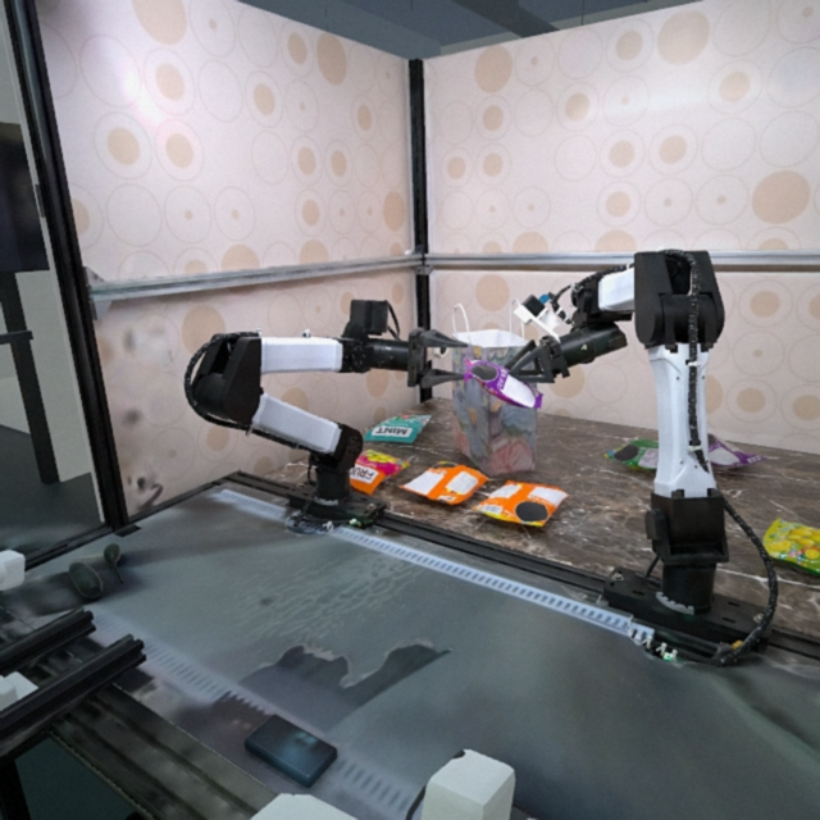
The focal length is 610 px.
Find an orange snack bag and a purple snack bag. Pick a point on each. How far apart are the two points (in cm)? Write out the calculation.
Orange snack bag: at (537, 497), depth ≈ 109.0 cm
Purple snack bag: at (484, 372), depth ≈ 103.5 cm
Gap across the image ≈ 24.2 cm
Depth gap = 109.0 - 103.5 = 5.5 cm
Total distance = sqrt(gap across the image^2 + depth gap^2) = sqrt(24.2^2 + 5.5^2) = 24.8 cm
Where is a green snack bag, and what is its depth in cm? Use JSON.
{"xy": [632, 451], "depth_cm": 129.5}
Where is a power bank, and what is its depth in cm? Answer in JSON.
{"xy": [270, 739], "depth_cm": 61.8}
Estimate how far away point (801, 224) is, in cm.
127.9
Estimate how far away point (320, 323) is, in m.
1.504
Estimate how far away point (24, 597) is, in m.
0.897
